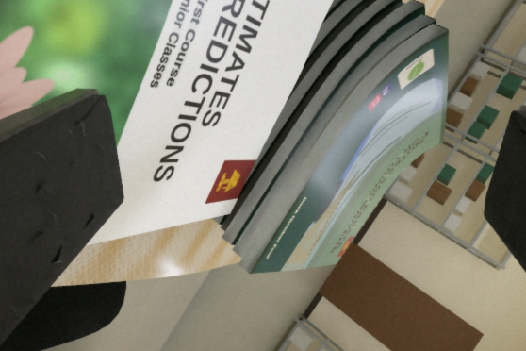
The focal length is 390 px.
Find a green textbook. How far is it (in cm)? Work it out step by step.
Pixel: (307, 208)
Opposite edges: (261, 272), (448, 58)
Apparent size = sqrt((448 - 261)**2 + (272 - 58)**2) = 284 px
Real size ~ 21.5 cm
Distance = focal length * real size / apparent size = 390 * 21.5 / 284 = 29.5 cm
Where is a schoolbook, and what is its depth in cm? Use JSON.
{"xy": [324, 63], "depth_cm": 28.6}
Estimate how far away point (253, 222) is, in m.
0.274
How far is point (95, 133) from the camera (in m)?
0.072
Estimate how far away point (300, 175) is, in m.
0.270
